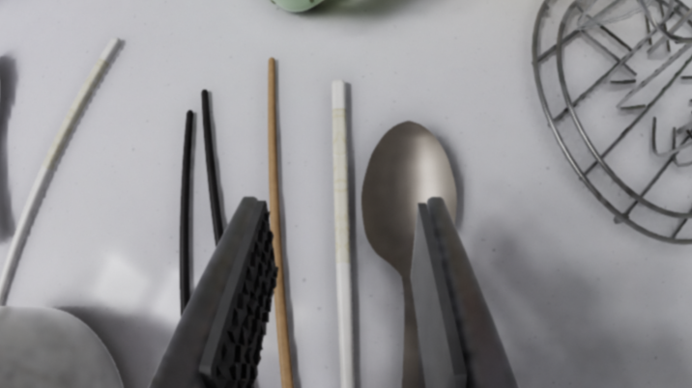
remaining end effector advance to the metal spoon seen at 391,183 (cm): 6
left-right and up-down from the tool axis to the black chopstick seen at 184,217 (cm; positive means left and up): (7, -3)
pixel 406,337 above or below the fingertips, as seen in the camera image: below
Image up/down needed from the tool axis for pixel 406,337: down
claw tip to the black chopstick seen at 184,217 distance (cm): 9
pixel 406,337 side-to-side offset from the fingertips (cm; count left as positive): -2
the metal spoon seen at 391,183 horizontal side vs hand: right
